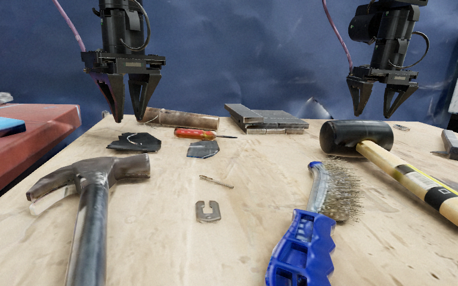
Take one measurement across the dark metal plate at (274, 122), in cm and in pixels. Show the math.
Actual size ~ 14.3 cm
Edge pixels: (240, 123), (308, 123)
Apparent size = 308 - 240 = 68 px
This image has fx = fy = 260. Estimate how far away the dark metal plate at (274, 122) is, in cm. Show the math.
Depth = focal length * actual size / apparent size = 260 * 14.3 / 68 = 54.7 cm
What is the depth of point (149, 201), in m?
0.26
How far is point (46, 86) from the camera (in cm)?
61.2
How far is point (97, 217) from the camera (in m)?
0.20
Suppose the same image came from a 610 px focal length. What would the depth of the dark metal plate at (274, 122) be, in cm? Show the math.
Depth = focal length * actual size / apparent size = 610 * 14.3 / 68 = 128.3 cm
